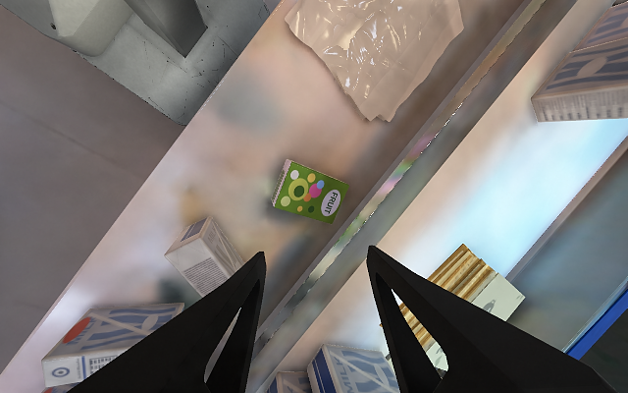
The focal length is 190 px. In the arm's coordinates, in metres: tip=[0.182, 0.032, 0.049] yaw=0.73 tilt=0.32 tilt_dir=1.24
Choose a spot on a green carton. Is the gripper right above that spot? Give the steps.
Green carton: pixel (311, 184)
Going straight down, the gripper lands at: (281, 192)
Error right in the picture ≈ 0.041 m
Error up in the picture ≈ 0.008 m
Picture right, in the arm's axes = (cos(yaw), sin(yaw)) = (cos(0.73), sin(0.73)) = (0.745, 0.667)
Picture up, in the arm's axes = (-sin(yaw), cos(yaw)) = (-0.667, 0.745)
Move = error right × picture right + error up × picture up = 0.041 × (0.745, 0.667) + 0.008 × (-0.667, 0.745) = (0.025, 0.033) m
Goal = tip + move = (0.182, 0.032) + (0.025, 0.033) = (0.207, 0.065) m
Length of the move = √(0.025² + 0.033²) = 0.041 m
Lined up (within 0.02 m)? 0.041 ≥ 0.02, so no
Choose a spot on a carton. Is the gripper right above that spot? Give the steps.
Carton: pixel (616, 17)
Going straight down, the gripper lands at: (281, 192)
Error right in the picture ≈ 0.343 m
Error up in the picture ≈ 0.179 m
Picture right, in the arm's axes = (cos(yaw), sin(yaw)) = (cos(0.73), sin(0.73)) = (0.745, 0.667)
Picture up, in the arm's axes = (-sin(yaw), cos(yaw)) = (-0.667, 0.745)
Move = error right × picture right + error up × picture up = 0.343 × (0.745, 0.667) + 0.179 × (-0.667, 0.745) = (0.136, 0.362) m
Goal = tip + move = (0.182, 0.032) + (0.136, 0.362) = (0.318, 0.394) m
Length of the move = √(0.136² + 0.362²) = 0.387 m
Lined up (within 0.02 m)? 0.387 ≥ 0.02, so no
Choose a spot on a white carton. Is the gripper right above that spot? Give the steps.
White carton: pixel (597, 89)
Going straight down, the gripper lands at: (281, 192)
Error right in the picture ≈ 0.271 m
Error up in the picture ≈ 0.104 m
Picture right, in the arm's axes = (cos(yaw), sin(yaw)) = (cos(0.73), sin(0.73)) = (0.745, 0.667)
Picture up, in the arm's axes = (-sin(yaw), cos(yaw)) = (-0.667, 0.745)
Move = error right × picture right + error up × picture up = 0.271 × (0.745, 0.667) + 0.104 × (-0.667, 0.745) = (0.133, 0.258) m
Goal = tip + move = (0.182, 0.032) + (0.133, 0.258) = (0.315, 0.290) m
Length of the move = √(0.133² + 0.258²) = 0.290 m
Lined up (within 0.02 m)? 0.290 ≥ 0.02, so no
